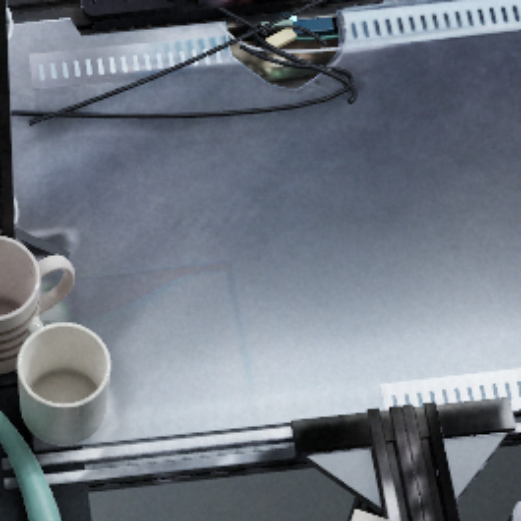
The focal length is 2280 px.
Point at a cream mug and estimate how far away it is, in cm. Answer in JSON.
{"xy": [50, 380], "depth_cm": 197.5}
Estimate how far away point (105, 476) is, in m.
1.943
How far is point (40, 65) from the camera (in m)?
2.122
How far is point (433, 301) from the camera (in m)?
2.010
